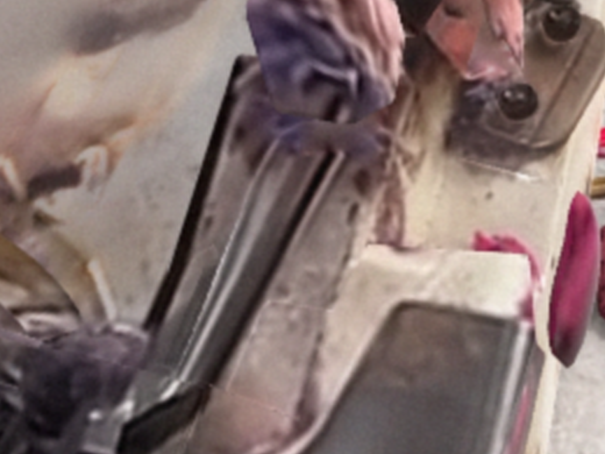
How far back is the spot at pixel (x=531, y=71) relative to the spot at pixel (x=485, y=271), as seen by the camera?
57mm

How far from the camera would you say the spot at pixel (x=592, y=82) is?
122mm

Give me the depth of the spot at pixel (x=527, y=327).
64mm

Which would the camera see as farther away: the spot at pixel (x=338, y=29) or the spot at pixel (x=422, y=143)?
the spot at pixel (x=422, y=143)

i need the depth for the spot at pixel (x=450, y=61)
131mm

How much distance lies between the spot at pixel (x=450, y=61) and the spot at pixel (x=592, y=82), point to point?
34mm

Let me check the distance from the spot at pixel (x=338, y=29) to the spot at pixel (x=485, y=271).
37mm

